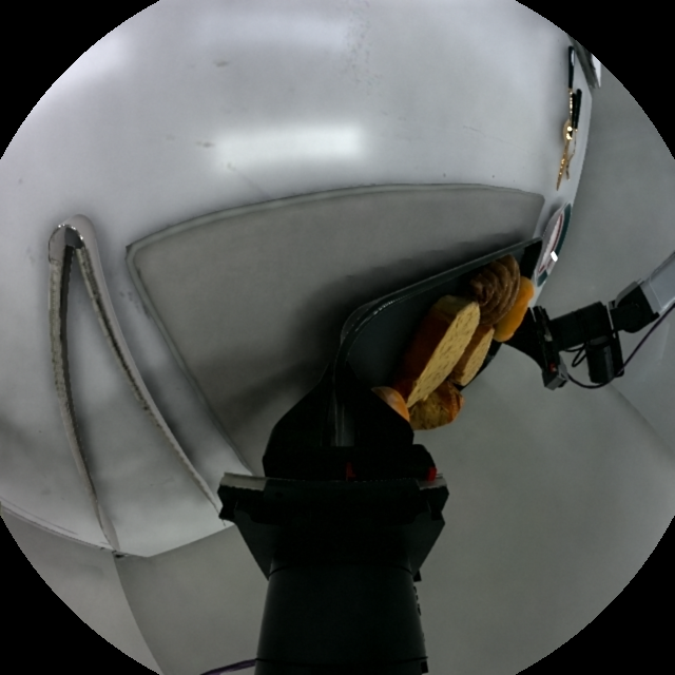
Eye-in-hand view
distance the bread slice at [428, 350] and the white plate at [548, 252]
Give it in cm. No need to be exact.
51 cm
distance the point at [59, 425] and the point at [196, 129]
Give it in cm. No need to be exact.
16 cm
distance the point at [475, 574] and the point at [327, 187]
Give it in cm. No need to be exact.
49 cm
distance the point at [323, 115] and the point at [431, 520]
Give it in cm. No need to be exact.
16 cm
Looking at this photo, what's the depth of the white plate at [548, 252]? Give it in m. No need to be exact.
0.43 m
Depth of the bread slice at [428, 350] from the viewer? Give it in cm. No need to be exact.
20 cm
